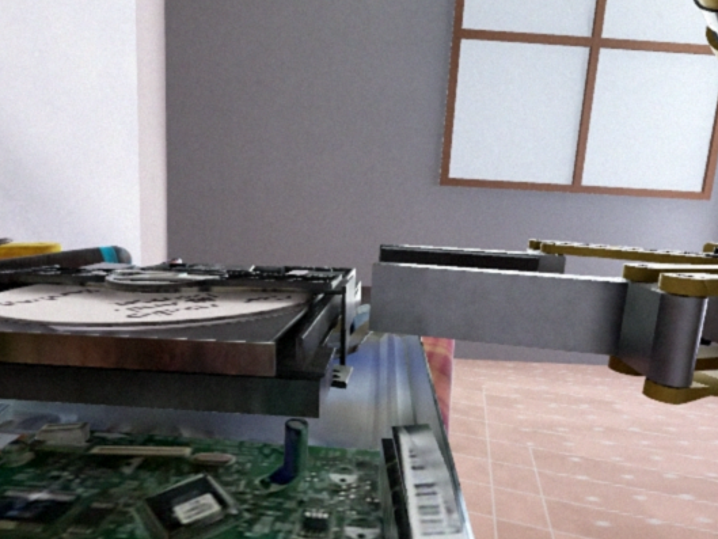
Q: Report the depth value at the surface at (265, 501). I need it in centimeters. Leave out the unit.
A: 10.5
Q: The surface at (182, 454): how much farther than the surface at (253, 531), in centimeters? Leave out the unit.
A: 2.8
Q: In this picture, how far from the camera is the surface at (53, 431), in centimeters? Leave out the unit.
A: 12.1
